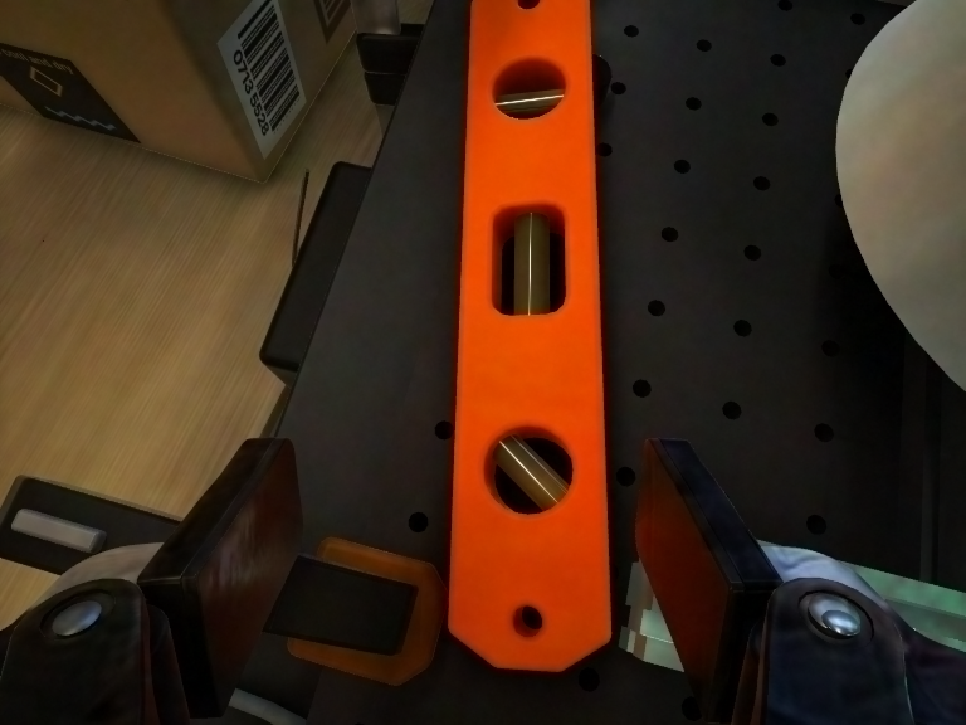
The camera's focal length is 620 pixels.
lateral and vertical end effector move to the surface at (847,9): right by 13 cm, up by 10 cm
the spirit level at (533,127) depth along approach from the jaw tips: 9 cm
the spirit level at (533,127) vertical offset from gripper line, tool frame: up by 6 cm
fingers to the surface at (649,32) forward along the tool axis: 14 cm
